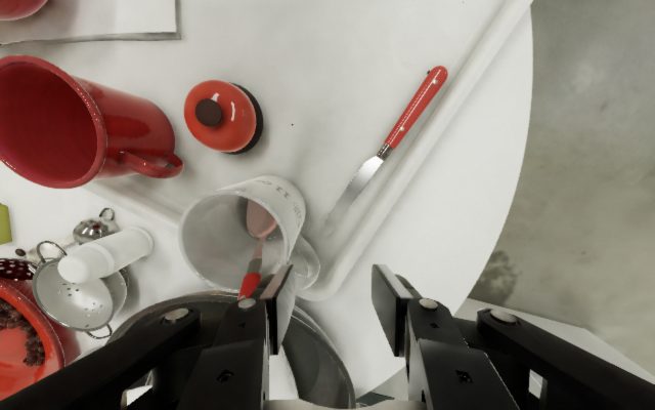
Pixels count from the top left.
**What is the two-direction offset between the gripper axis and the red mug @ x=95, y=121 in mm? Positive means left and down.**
[167, -98]

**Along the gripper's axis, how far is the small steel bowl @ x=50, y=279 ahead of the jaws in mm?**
132

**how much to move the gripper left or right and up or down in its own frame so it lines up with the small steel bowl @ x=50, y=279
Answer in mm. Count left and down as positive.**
[338, 57]

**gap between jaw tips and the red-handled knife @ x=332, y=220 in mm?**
130

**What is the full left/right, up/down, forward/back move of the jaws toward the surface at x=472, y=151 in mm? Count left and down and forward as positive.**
[-157, -94, 120]

